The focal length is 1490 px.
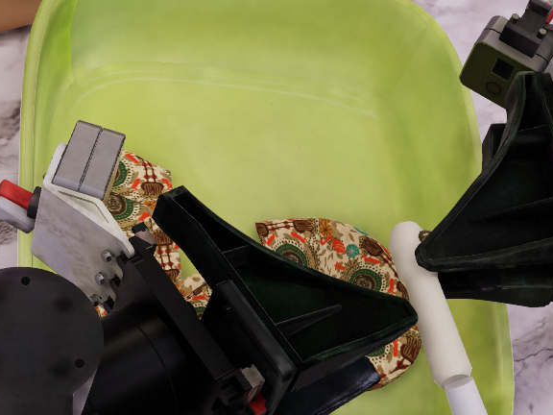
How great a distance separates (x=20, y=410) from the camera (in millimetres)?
523

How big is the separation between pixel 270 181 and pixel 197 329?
1.128 feet

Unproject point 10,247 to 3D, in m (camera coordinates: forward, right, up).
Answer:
(0.899, -0.161, -0.024)

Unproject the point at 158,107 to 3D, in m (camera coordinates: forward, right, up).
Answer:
(0.970, -0.077, 0.065)

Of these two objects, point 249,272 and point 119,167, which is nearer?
point 249,272

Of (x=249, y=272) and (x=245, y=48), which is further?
(x=245, y=48)

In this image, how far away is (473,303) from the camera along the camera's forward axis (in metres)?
0.899

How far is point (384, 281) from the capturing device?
0.941 m

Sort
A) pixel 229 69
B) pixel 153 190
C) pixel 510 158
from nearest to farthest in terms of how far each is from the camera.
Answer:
pixel 510 158 → pixel 153 190 → pixel 229 69

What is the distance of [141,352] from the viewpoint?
627 mm

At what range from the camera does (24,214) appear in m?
0.704

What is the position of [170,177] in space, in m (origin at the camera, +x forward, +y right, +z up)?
(0.938, -0.067, 0.019)

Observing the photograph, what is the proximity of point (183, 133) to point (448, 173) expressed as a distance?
173 mm

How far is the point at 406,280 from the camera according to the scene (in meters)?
0.720

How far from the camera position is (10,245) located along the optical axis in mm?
900

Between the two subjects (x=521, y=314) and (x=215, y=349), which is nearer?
(x=215, y=349)

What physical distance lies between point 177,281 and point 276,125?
143 mm

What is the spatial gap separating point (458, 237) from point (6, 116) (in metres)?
0.346

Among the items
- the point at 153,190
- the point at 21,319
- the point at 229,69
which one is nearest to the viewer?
the point at 21,319

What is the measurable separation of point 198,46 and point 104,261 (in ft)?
1.133

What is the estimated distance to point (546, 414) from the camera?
0.939m

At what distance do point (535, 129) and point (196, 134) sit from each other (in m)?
0.286

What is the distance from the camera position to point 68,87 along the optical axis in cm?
95.3
